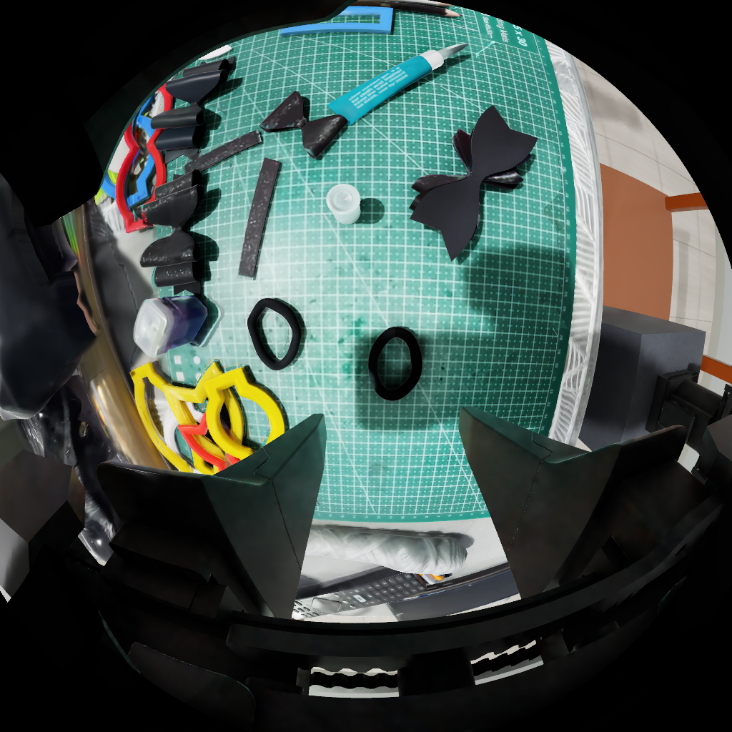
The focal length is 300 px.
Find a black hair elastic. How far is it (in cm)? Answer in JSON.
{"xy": [417, 356], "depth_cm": 17.6}
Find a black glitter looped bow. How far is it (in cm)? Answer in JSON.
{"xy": [174, 252], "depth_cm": 14.9}
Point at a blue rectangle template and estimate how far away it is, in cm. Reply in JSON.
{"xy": [379, 30], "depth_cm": 11.0}
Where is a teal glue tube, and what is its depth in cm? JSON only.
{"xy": [357, 96], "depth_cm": 13.1}
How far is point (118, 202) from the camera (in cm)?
14.3
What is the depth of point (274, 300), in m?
0.17
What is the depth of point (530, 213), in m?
0.15
